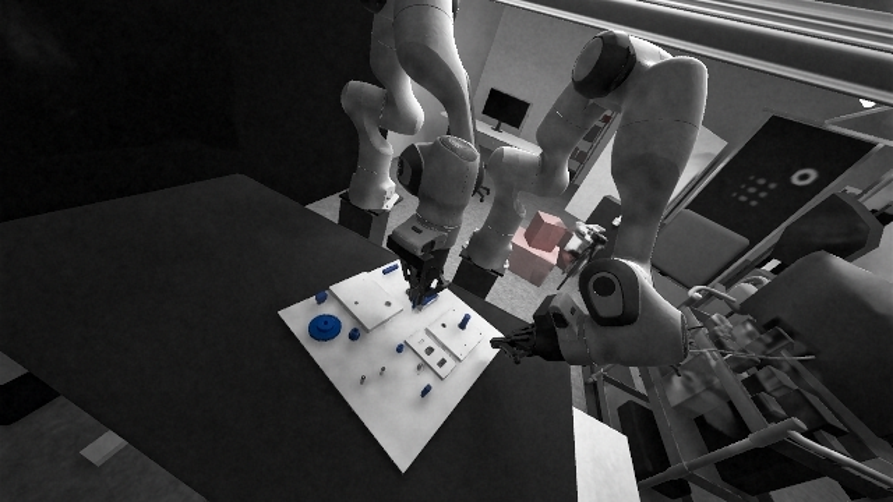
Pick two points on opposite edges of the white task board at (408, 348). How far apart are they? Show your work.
Actual span ≈ 37.9 cm
Edges: (353, 276), (454, 407)
Apparent span = √((454 − 353)² + (407 − 276)²) = 165 px
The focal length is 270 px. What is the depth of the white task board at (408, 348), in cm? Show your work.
Depth = focal length × actual span / apparent span = 270 × 37.9 / 165 = 62.0 cm
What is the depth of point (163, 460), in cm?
34.5
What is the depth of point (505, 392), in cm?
58.1
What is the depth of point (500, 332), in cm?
71.6
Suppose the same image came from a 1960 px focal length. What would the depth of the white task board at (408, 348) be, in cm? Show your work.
Depth = focal length × actual span / apparent span = 1960 × 37.9 / 165 = 450.2 cm
